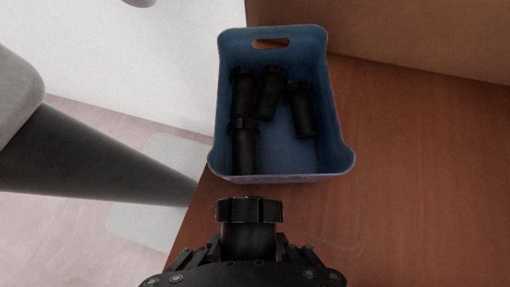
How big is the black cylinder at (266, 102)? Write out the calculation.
Physical span: about 8.5 cm
Opposite edges: (261, 120), (275, 74)
Span in the image = sqrt((275 - 261)^2 + (120 - 74)^2) = 48 px
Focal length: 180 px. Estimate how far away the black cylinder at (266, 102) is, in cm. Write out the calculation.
Distance from the camera = focal length * physical span / span in the image = 180 * 8.5 / 48 = 31.9 cm
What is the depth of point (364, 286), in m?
0.25
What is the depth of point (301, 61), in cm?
34.3
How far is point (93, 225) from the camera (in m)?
1.00
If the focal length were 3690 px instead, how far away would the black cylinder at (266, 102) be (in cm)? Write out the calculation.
Distance from the camera = focal length * physical span / span in the image = 3690 * 8.5 / 48 = 653.4 cm
